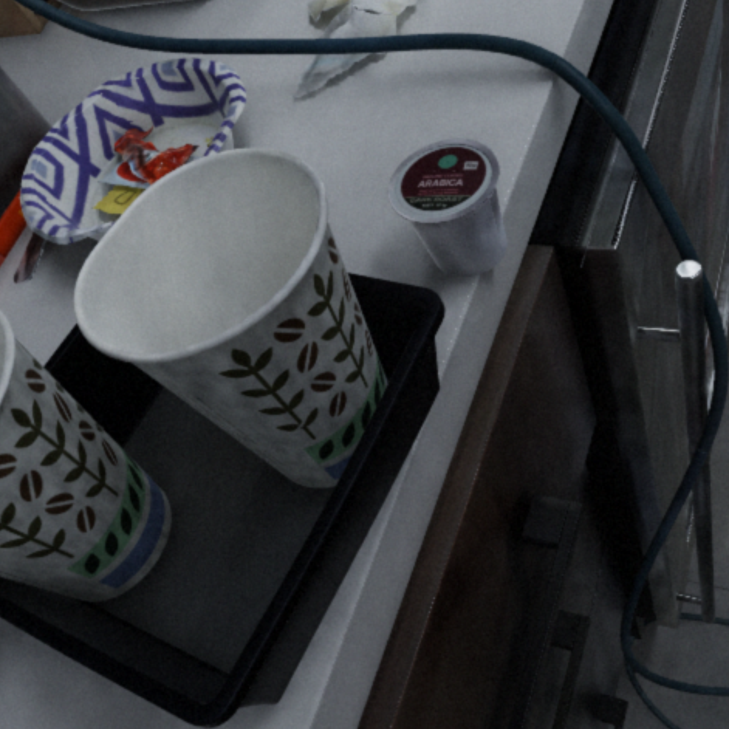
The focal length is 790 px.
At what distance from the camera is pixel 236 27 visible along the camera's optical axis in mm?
589

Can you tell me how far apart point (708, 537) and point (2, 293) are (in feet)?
2.00

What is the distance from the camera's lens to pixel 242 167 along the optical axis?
28.4cm

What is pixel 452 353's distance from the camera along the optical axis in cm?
35.1

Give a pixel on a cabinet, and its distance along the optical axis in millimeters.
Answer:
[440, 647], 342 millimeters

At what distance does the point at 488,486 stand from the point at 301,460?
4.33 inches

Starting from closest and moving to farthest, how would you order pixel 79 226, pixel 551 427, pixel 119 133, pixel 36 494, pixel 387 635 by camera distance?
1. pixel 36 494
2. pixel 387 635
3. pixel 551 427
4. pixel 79 226
5. pixel 119 133

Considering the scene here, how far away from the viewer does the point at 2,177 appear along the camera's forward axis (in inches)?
21.19

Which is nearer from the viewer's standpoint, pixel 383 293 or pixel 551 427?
pixel 383 293

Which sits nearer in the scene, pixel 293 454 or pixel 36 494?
pixel 36 494

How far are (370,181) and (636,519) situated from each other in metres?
0.44

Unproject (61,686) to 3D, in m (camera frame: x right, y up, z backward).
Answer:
(-0.123, -0.131, -0.324)

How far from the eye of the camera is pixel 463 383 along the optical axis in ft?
1.20

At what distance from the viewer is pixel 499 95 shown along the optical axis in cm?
43.8

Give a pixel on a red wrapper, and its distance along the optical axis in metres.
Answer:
(140, 155), 0.500 metres

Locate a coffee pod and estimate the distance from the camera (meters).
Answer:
(435, 189), 0.345 meters

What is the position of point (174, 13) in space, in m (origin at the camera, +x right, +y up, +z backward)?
(-0.147, 0.272, -0.637)

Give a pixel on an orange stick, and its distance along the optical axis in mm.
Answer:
(14, 214), 525 mm

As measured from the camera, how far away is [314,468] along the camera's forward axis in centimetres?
31.1

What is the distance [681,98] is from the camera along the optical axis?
531 mm

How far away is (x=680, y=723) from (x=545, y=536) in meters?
0.73

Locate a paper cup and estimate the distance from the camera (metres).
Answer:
(254, 339), 0.239 metres
